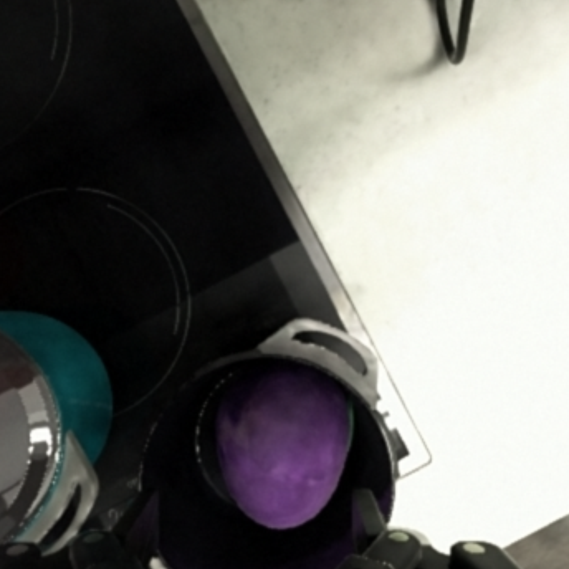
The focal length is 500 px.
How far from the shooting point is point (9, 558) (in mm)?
125

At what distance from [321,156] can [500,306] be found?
5.63 inches

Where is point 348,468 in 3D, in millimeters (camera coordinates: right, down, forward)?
(38, 109, 291)

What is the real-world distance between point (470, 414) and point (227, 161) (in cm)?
21.4

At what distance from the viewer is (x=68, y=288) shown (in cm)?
30.0

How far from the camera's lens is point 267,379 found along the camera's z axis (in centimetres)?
25.0

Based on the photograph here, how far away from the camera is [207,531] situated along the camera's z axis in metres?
0.260

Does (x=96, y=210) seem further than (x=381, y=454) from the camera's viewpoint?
Yes

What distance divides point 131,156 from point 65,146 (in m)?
0.040

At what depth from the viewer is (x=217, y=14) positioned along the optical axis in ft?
1.012

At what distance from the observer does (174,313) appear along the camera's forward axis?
29.9 centimetres

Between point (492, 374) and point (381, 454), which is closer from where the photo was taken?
point (381, 454)

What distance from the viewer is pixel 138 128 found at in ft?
0.991

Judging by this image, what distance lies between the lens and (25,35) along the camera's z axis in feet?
0.996

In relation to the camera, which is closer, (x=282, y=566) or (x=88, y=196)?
(x=282, y=566)

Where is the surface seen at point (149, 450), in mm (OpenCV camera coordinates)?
(-61, 76, 224)

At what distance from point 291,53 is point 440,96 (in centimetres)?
9.5
